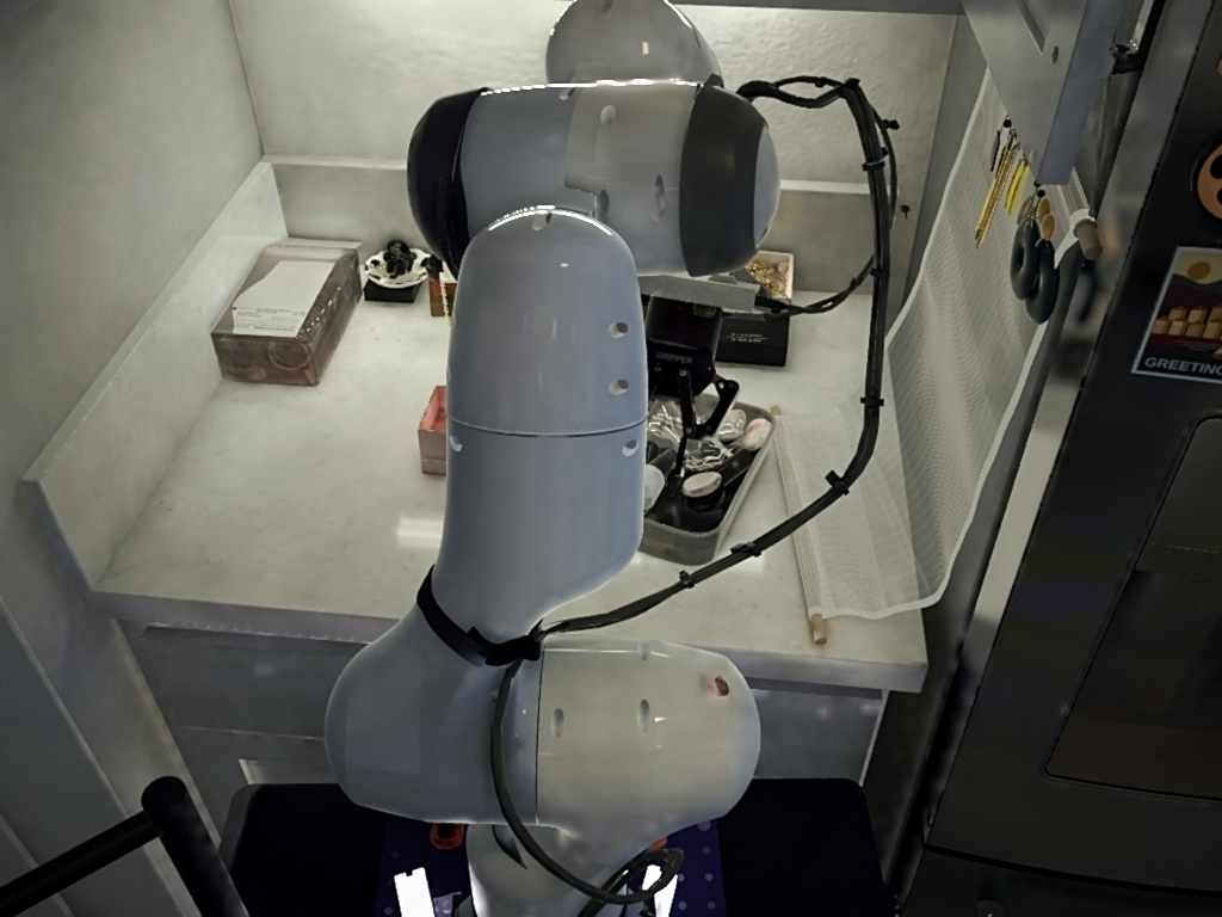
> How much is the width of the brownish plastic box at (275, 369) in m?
0.158 m
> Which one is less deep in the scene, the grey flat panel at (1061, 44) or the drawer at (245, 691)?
the grey flat panel
